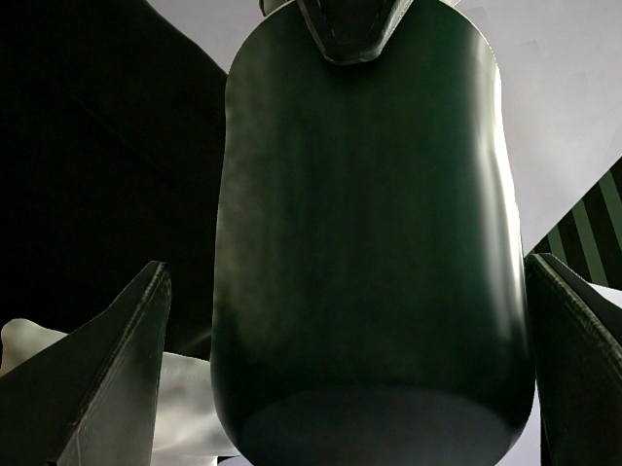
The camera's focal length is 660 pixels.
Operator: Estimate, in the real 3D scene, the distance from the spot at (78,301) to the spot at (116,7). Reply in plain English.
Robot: Straight line: 27.5 centimetres.
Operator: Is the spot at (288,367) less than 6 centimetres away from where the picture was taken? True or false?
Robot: False
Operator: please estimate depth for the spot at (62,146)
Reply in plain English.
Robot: Roughly 51.7 centimetres from the viewpoint.
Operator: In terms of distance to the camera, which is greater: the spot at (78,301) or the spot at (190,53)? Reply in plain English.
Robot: Probably the spot at (78,301).
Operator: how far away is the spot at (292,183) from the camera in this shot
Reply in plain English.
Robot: Looks like 14.1 centimetres.
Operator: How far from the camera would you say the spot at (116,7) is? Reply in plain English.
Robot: I'd estimate 45.2 centimetres.
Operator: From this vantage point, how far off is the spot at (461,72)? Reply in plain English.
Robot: About 16.8 centimetres.
